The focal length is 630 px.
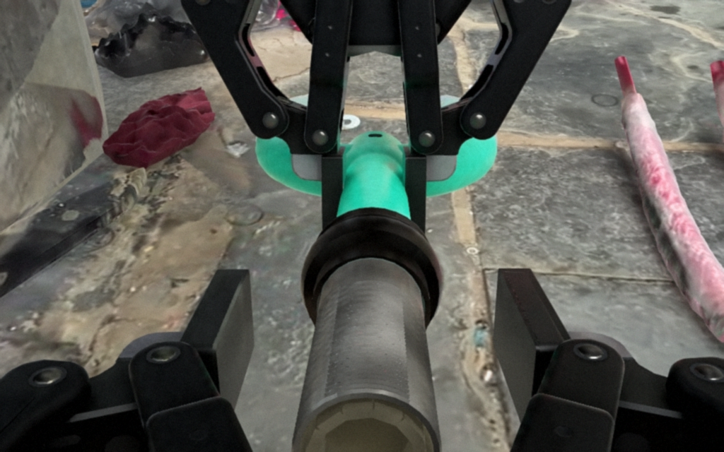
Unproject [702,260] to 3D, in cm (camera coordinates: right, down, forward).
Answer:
(22.6, 2.3, 41.8)

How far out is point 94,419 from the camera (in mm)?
106

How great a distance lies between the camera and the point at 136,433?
4.30 inches

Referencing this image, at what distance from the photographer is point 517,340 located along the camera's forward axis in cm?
13.5

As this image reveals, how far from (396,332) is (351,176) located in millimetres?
125

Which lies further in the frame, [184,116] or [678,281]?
[184,116]

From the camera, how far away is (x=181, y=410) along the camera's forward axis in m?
0.091

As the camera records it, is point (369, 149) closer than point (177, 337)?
No

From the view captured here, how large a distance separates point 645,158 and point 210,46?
415mm

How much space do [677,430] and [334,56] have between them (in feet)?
0.515

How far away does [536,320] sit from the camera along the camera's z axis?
12.9cm

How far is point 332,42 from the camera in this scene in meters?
0.215

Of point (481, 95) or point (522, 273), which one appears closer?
point (522, 273)

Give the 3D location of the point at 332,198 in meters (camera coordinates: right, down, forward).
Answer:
(-0.011, -0.010, 0.236)

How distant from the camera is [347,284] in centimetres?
14.1

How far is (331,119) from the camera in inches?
8.89

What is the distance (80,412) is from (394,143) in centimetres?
19.3
